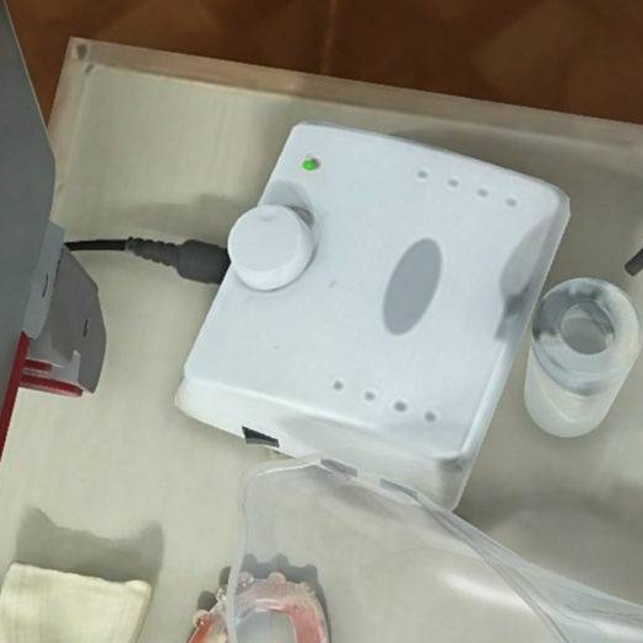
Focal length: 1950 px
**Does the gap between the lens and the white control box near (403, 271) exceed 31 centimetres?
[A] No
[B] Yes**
B

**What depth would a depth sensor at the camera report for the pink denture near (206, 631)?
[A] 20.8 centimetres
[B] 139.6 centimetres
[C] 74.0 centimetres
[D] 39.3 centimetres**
C

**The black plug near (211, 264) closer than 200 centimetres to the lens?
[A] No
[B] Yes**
B

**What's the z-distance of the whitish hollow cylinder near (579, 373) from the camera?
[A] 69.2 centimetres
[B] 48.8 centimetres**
A

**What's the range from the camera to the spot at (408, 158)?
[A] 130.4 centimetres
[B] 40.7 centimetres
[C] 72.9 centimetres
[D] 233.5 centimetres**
C

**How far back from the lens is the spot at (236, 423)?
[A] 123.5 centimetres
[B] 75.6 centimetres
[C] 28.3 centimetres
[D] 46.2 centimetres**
B

